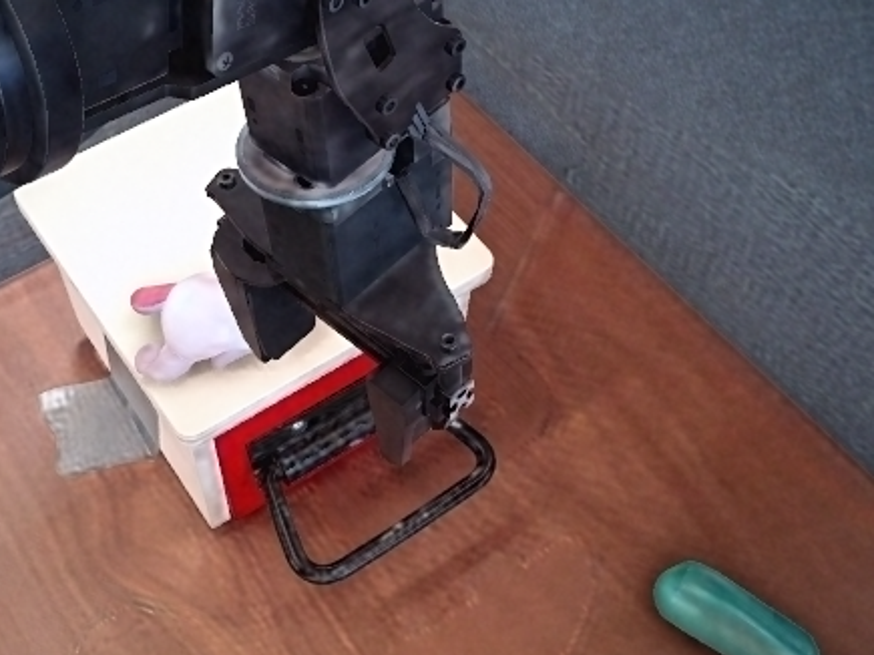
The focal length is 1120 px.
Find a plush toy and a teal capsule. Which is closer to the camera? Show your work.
Plush toy: pixel (199, 312), depth ≈ 41.1 cm
Teal capsule: pixel (698, 599), depth ≈ 46.7 cm
Compare the depths: 41.1 < 46.7
Closer to the camera: plush toy
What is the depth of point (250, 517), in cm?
50.9
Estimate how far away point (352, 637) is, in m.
0.482
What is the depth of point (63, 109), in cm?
17.9
